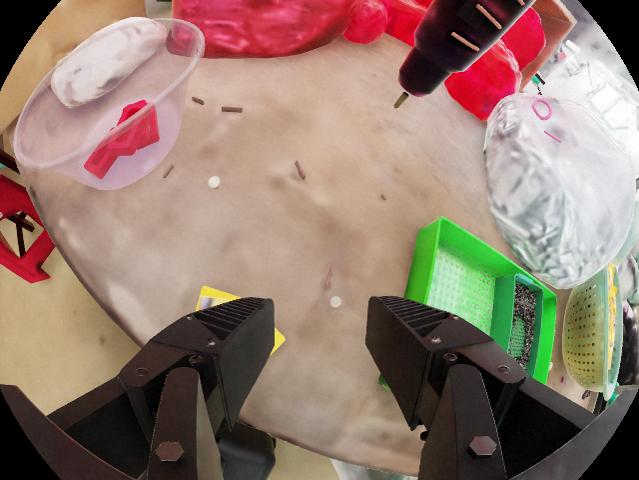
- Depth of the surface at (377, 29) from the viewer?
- 25.5 cm, roughly.
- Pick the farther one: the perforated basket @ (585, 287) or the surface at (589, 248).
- My answer is the perforated basket @ (585, 287).
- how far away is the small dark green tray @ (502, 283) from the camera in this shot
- It's 19.8 cm away.
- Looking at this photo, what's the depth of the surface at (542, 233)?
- It's roughly 19.1 cm from the lens.
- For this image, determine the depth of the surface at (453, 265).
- Roughly 20.1 cm from the viewpoint.
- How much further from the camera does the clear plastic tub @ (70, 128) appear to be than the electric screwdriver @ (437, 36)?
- That's about 4.7 cm.
